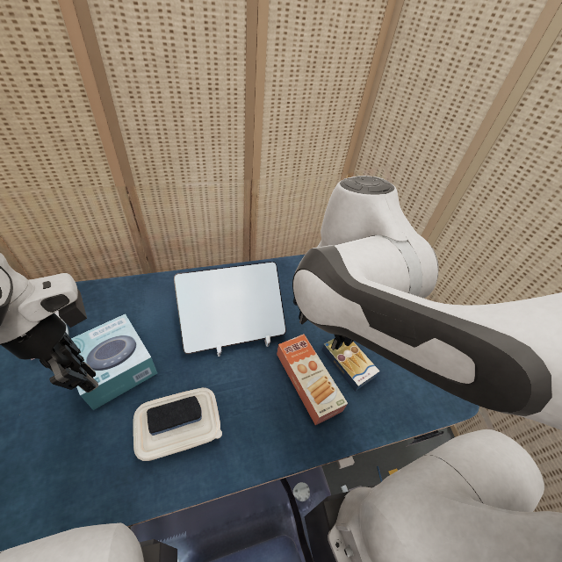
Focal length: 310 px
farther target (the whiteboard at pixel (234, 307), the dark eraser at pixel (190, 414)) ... the whiteboard
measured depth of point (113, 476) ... 657mm
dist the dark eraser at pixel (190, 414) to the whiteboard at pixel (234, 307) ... 305mm
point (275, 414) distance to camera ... 780mm
